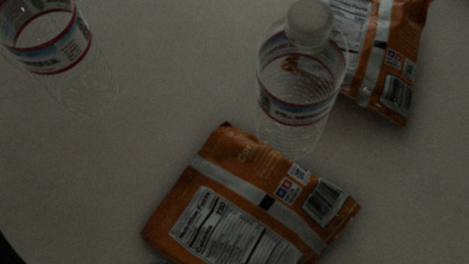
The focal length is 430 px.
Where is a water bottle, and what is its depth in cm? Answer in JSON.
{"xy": [50, 36], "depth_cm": 31.4}
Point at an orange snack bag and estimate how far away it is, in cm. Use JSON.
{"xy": [275, 229], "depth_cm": 36.4}
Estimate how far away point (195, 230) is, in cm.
37.9
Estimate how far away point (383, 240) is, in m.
0.39
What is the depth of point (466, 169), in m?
0.42
